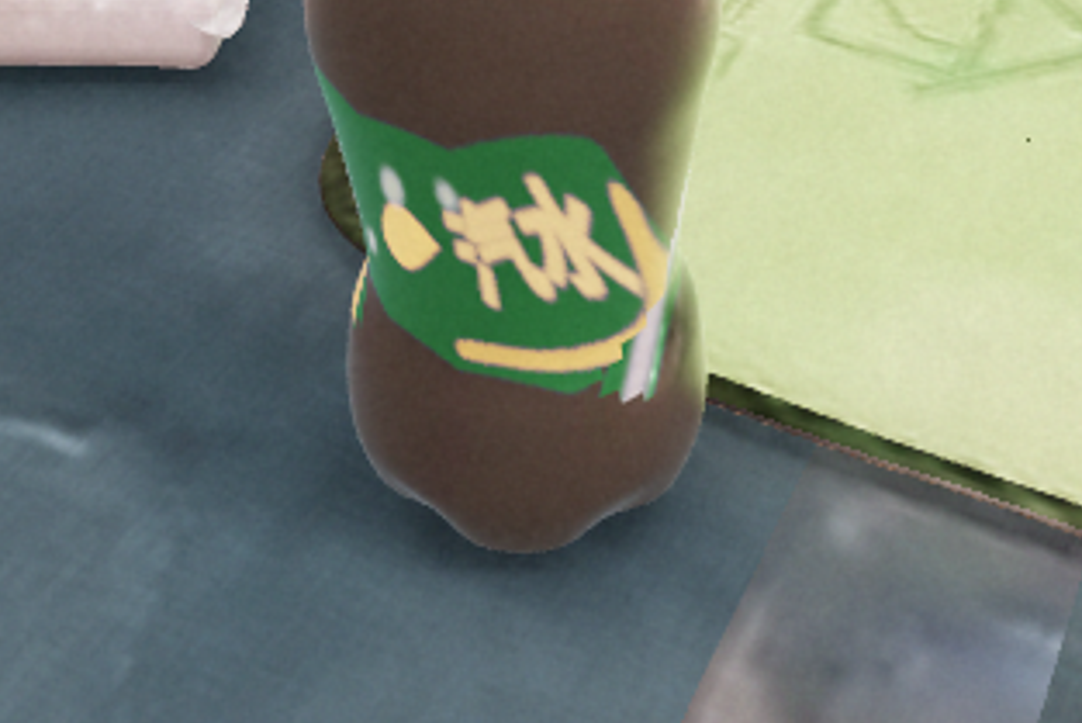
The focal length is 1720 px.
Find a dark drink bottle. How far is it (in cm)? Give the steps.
Pixel: (547, 236)
Opposite edges: (342, 152), (693, 152)
Size in the image = 693 - 342 = 351 px
Physical size ~ 5.3 cm
Distance from the camera = focal length * physical size / size in the image = 1720 * 5.3 / 351 = 26.0 cm
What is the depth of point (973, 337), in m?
0.34
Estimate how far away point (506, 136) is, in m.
0.24
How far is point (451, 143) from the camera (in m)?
0.24
